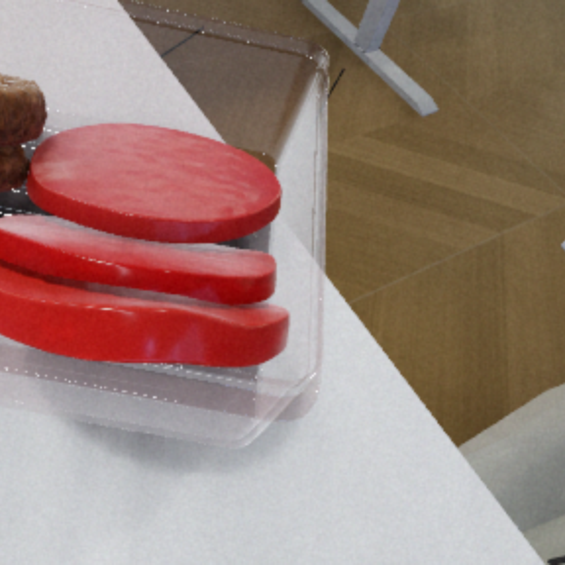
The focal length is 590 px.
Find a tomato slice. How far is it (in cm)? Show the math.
Position in the image: (197, 193)
Opposite edges: (29, 163), (280, 204)
Span in pixels = √((280 - 29)² + (204 - 163)²) = 254 px
Real span ≈ 8.0 cm
Distance from the camera = focal length · real span / span in pixels = 590 · 8.0 / 254 = 18.6 cm
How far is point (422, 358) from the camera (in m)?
1.195
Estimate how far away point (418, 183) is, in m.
1.487
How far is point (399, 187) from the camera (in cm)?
146.7
